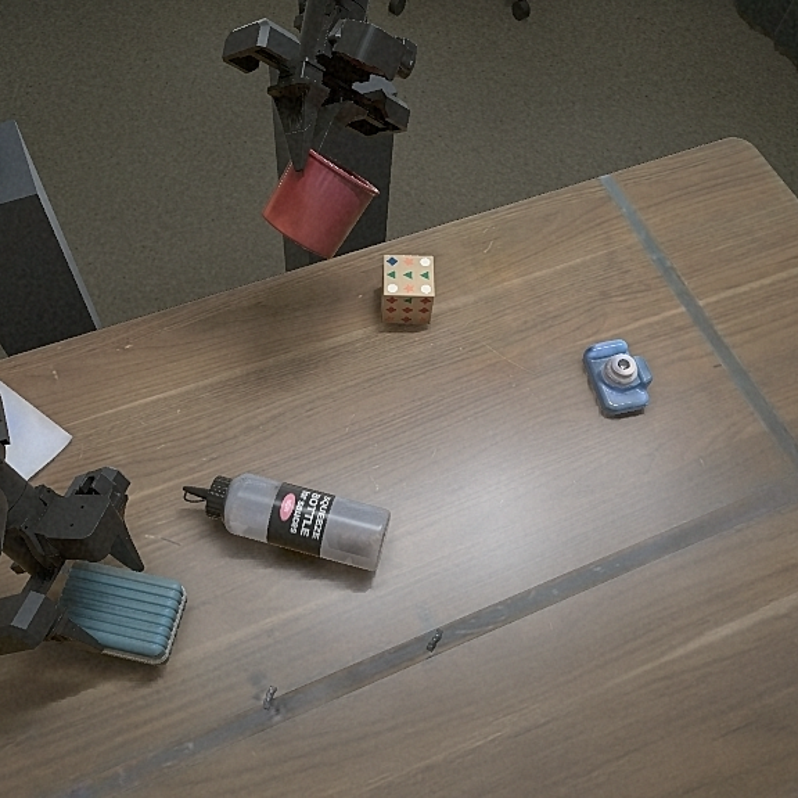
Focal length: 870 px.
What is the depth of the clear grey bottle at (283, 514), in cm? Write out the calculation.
Real size ≈ 16.3 cm
Opposite edges: (223, 498), (384, 541)
Apparent size = √((384 − 223)² + (541 − 498)²) = 167 px
Distance from the camera = focal length × real size / apparent size = 870 × 16.3 / 167 = 84.9 cm
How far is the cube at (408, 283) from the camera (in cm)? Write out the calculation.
Real size ≈ 7.9 cm
Opposite edges: (408, 254), (408, 323)
Apparent size = 323 − 254 = 69 px
Distance from the camera = focal length × real size / apparent size = 870 × 7.9 / 69 = 99.6 cm
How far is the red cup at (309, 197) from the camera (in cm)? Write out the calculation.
Real size ≈ 8.2 cm
Opposite edges: (279, 178), (353, 226)
Apparent size = √((353 − 279)² + (226 − 178)²) = 88 px
Distance from the camera = focal length × real size / apparent size = 870 × 8.2 / 88 = 81.1 cm
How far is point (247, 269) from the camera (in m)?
2.130
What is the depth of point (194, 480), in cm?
92.1
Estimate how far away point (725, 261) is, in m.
1.072
